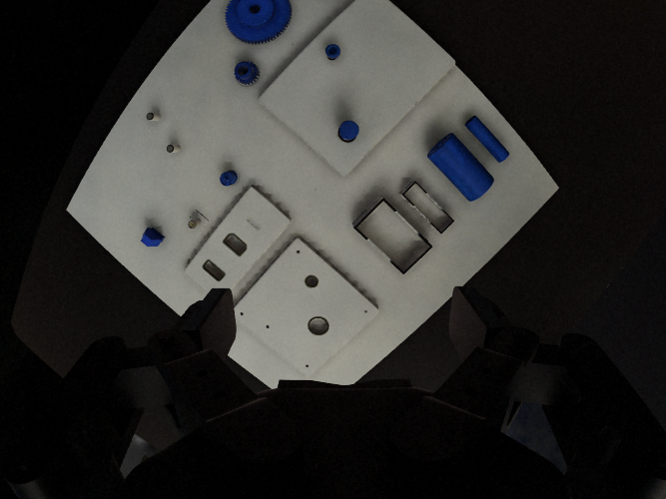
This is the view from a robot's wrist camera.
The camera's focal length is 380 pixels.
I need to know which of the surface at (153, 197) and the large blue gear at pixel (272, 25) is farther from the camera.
Looks like the surface at (153, 197).
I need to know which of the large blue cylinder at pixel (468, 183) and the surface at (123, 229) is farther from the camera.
Looks like the surface at (123, 229).
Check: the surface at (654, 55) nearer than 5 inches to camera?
No.
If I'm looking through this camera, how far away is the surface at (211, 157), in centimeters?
Depth: 35.2 centimeters.
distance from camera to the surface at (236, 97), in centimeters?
Maybe 33.6 centimeters.
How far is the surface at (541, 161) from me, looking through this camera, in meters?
I'd estimate 0.350 meters.
